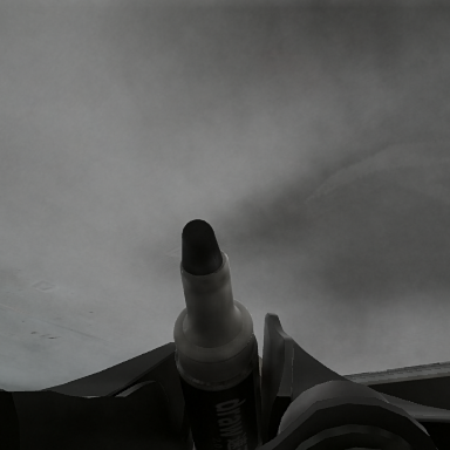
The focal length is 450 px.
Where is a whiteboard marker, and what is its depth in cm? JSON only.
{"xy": [215, 316], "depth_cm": 6.8}
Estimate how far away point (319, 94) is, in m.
0.116
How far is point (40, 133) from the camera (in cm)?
14.2
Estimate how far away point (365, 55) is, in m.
0.105
